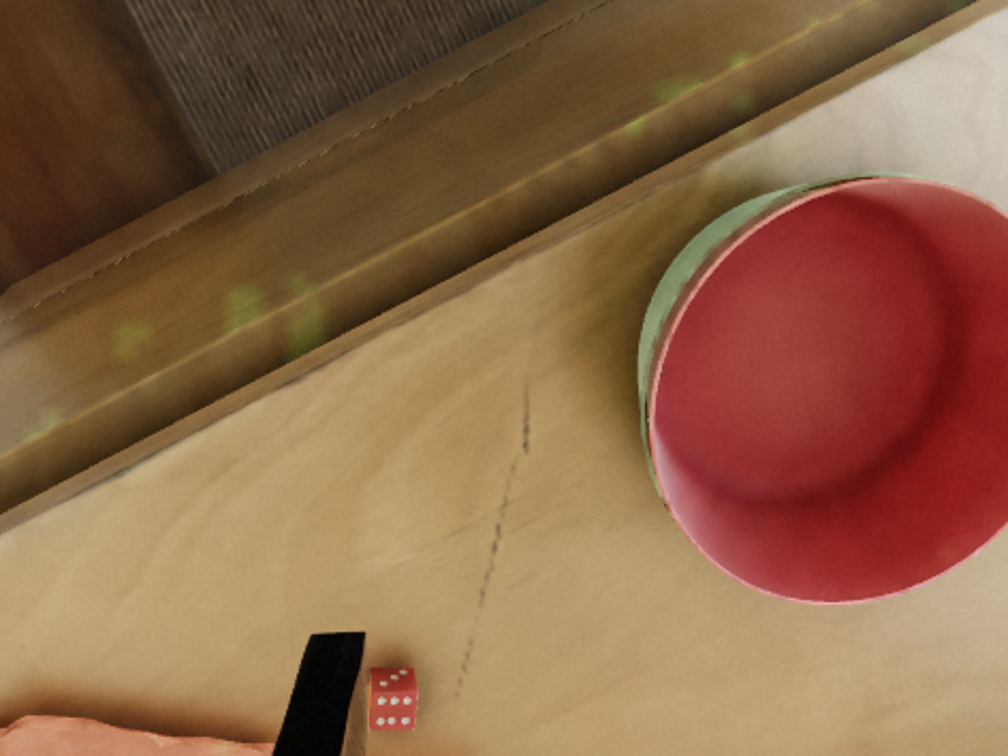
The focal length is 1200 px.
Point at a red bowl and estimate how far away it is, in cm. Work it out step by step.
Position in the image: (919, 263)
Opposite edges: (823, 188), (904, 593)
Span in pixels = sqrt((904 - 823)^2 + (593 - 188)^2) = 413 px
Physical span: about 11.7 cm
Distance from the camera = focal length * physical span / span in pixels = 1200 * 11.7 / 413 = 34.0 cm
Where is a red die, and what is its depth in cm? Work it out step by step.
Position in the image: (391, 707)
Opposite edges: (392, 668), (392, 729)
Span in pixels = 729 - 668 = 61 px
Physical span: about 1.8 cm
Distance from the camera = focal length * physical span / span in pixels = 1200 * 1.8 / 61 = 35.4 cm
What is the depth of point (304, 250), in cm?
45.0
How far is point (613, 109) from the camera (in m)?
0.415
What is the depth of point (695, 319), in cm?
35.0
